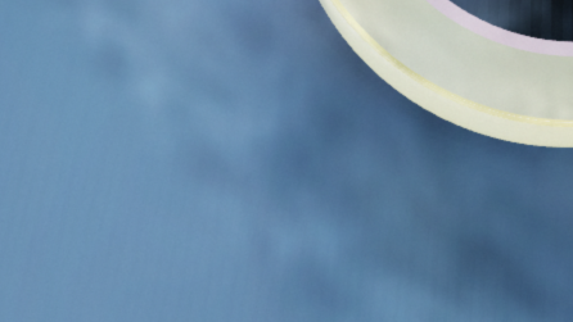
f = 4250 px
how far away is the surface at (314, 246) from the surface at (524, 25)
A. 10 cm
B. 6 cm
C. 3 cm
B. 6 cm
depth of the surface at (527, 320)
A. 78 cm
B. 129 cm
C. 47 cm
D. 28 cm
A. 78 cm
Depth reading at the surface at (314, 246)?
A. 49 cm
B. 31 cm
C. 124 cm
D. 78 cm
D. 78 cm
